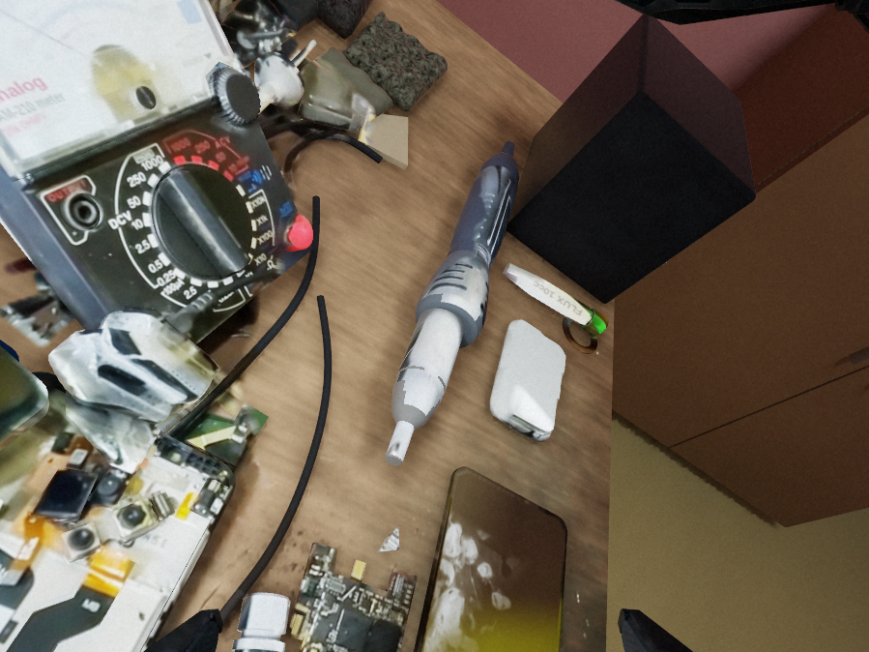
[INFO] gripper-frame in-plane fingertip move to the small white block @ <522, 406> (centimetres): 5.0 right; 6.5 down
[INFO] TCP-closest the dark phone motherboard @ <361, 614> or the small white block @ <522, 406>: dark phone motherboard
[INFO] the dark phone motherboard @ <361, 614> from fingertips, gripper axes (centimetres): 2.6 left; 8.7 down; 6.9 forward
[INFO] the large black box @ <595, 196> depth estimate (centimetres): 35.1
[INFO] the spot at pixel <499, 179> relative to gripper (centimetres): 4.3 right; 3.4 up; 29.4 forward
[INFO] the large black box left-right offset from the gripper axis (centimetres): 10.1 right
